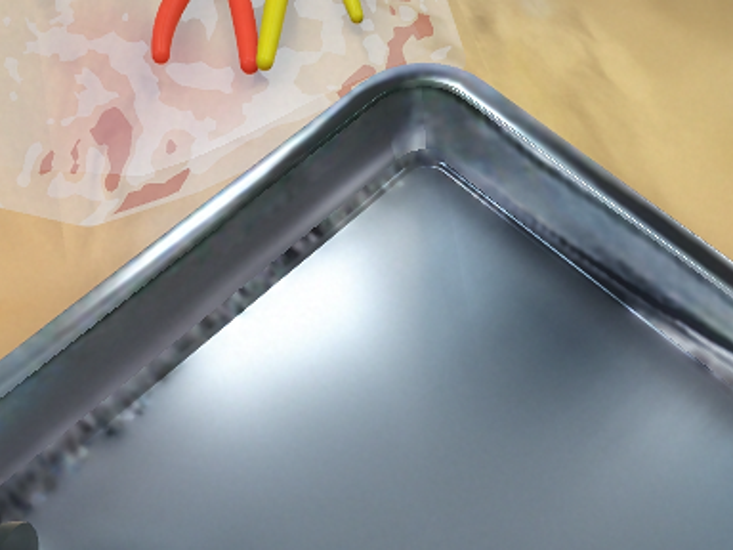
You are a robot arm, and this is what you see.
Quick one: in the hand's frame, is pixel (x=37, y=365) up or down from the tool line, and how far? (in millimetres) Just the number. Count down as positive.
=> 127
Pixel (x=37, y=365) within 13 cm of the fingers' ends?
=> no
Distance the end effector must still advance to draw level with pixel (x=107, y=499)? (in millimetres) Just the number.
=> 223
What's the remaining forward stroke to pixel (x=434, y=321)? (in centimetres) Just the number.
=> 28.6
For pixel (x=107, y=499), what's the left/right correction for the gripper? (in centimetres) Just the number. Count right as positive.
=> -14.3
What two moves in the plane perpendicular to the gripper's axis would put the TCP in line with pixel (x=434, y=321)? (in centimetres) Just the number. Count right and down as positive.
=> (-1.7, 13.8)
